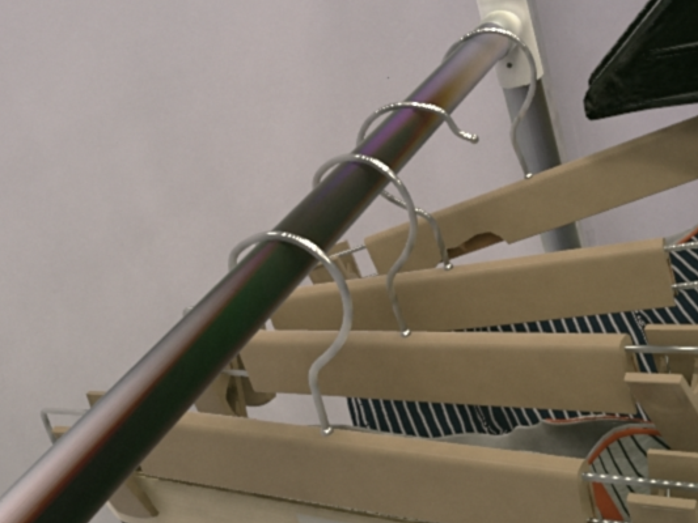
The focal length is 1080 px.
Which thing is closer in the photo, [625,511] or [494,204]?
[625,511]

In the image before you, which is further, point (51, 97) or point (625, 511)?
point (51, 97)

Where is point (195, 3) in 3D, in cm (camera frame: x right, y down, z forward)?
(-11.0, -18.7, 79.2)

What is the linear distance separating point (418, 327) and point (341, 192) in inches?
4.87

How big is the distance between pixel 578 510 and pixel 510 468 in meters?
0.024

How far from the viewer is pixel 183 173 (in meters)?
0.782

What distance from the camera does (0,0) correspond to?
662 mm

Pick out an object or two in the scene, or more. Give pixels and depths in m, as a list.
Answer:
- wooden hanger (545,199): 0.531 m

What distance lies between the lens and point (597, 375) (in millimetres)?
371

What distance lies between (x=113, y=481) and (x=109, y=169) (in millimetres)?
493

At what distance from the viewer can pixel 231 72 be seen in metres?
0.821

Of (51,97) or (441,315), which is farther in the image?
(51,97)

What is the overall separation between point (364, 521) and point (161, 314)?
40.8cm

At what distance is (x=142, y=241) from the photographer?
750 millimetres

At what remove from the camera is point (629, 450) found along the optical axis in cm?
38.9

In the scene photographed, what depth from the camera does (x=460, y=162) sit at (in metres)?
1.088

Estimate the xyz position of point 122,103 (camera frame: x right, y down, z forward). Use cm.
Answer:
(-15.1, -10.6, 73.7)

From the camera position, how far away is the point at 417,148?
0.432 m
